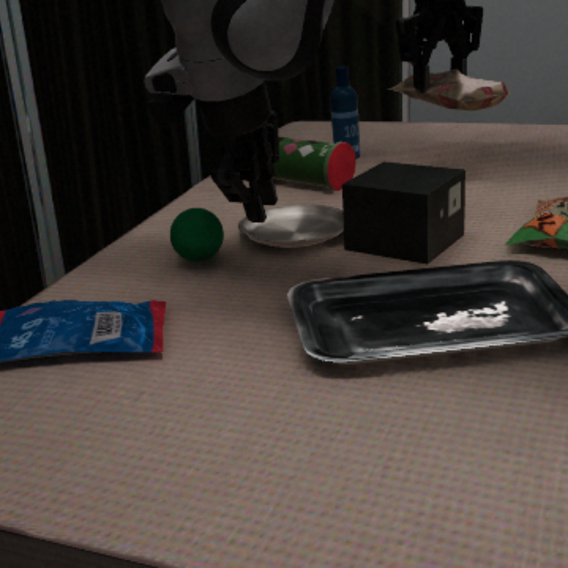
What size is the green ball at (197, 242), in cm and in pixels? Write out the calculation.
Actual size ~ 6.2 cm
Endpoints: (197, 208), (197, 261)
Size in pixels = 261 - 208 = 53 px
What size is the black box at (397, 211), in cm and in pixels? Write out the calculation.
Actual size ~ 15.0 cm
Endpoints: (342, 206), (465, 218)
Size in pixels = sqrt((465 - 342)**2 + (218 - 206)**2) = 124 px
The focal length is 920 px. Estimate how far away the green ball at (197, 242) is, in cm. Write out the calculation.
Depth = focal length * actual size / size in pixels = 920 * 6.2 / 53 = 107.6 cm
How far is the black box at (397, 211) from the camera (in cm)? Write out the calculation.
Depth = focal length * actual size / size in pixels = 920 * 15.0 / 124 = 111.3 cm
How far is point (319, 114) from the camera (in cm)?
175.5
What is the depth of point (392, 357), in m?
0.822
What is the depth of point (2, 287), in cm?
127.2
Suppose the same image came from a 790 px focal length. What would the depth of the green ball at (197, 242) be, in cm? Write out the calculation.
Depth = focal length * actual size / size in pixels = 790 * 6.2 / 53 = 92.4 cm
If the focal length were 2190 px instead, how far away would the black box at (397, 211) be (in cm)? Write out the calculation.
Depth = focal length * actual size / size in pixels = 2190 * 15.0 / 124 = 264.9 cm
